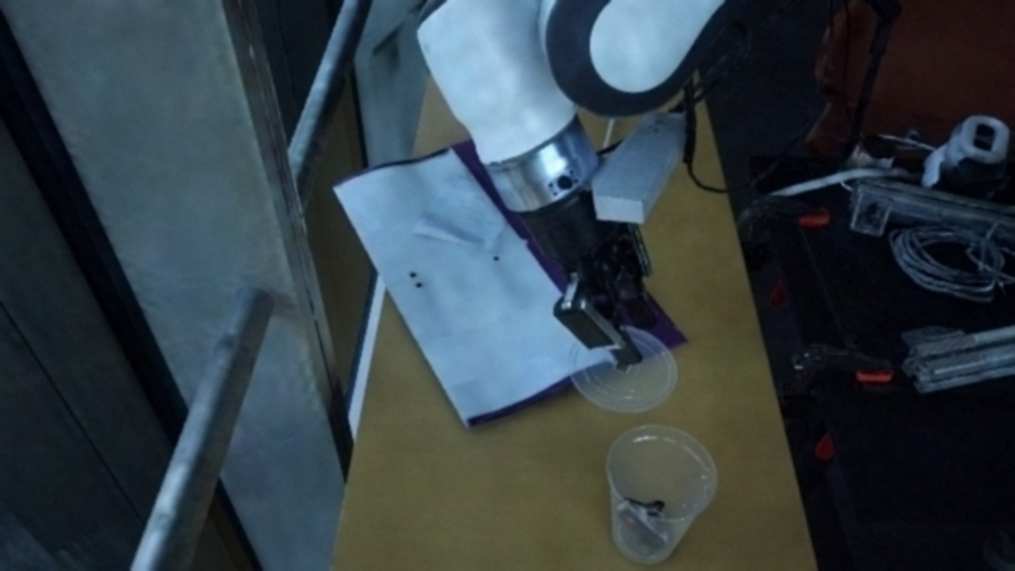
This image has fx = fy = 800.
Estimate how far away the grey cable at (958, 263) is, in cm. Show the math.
Physical size ≈ 12.8 cm
Edge pixels: (900, 267), (1003, 261)
Size in the image = √((1003 − 900)² + (267 − 261)²) = 103 px
Distance = focal length × physical size ÷ size in the image = 800 × 12.8 ÷ 103 = 99.4 cm
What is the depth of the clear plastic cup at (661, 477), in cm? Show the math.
Physical size ≈ 12.5 cm
Edge pixels: (657, 425), (669, 554)
Size in the image = √((669 − 657)² + (554 − 425)²) = 130 px
Distance = focal length × physical size ÷ size in the image = 800 × 12.5 ÷ 130 = 76.9 cm
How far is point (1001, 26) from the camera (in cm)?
182.6
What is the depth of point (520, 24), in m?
0.583
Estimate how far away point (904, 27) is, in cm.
187.6
